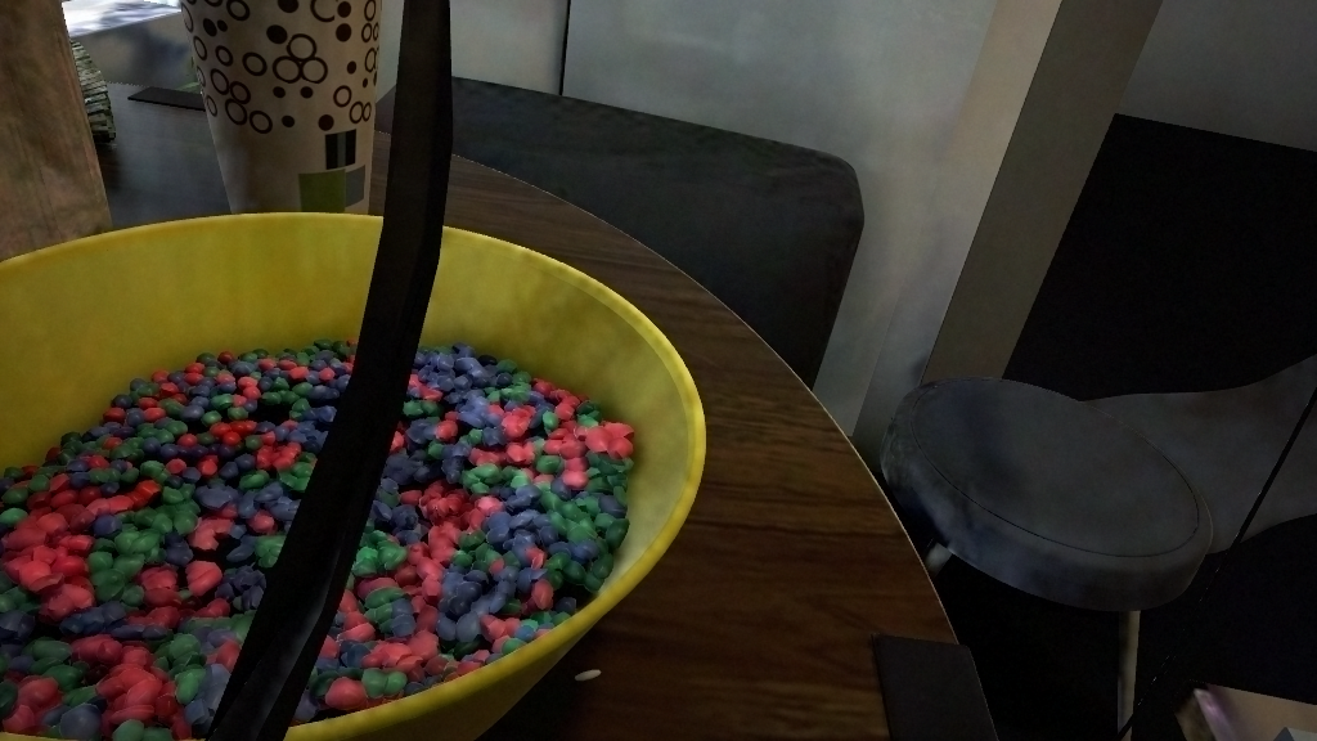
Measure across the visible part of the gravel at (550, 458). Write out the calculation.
True size ~ 4.4 cm
Opposite edges: (459, 480), (628, 440)
Apparent size = sqrt((628 - 459)**2 + (480 - 440)**2) = 174 px
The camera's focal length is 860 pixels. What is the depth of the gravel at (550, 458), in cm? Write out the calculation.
Distance = focal length * true size / apparent size = 860 * 4.4 / 174 = 21.7 cm
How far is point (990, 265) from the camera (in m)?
1.83
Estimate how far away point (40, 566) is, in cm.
17.5
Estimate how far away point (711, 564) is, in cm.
24.9
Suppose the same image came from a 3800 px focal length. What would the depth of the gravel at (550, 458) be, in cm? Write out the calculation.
Distance = focal length * true size / apparent size = 3800 * 4.4 / 174 = 96.1 cm
